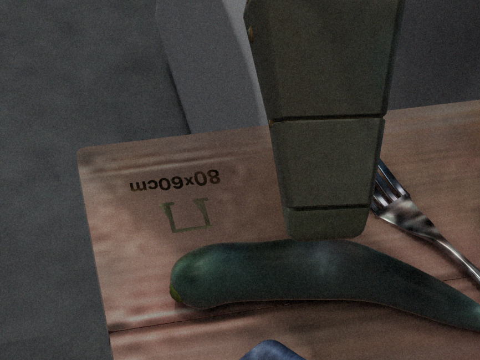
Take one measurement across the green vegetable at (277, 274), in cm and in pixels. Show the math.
True size ≈ 15.7 cm
Endpoints: (172, 266), (456, 289)
Apparent size = sqrt((456 - 172)^2 + (289 - 266)^2) = 285 px
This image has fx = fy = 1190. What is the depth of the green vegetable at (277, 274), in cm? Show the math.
Depth = focal length * true size / apparent size = 1190 * 15.7 / 285 = 65.6 cm
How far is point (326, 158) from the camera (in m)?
0.391
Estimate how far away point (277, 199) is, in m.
0.729
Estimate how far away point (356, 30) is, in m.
0.382
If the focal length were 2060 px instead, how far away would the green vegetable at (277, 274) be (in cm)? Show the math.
Depth = focal length * true size / apparent size = 2060 * 15.7 / 285 = 113.5 cm
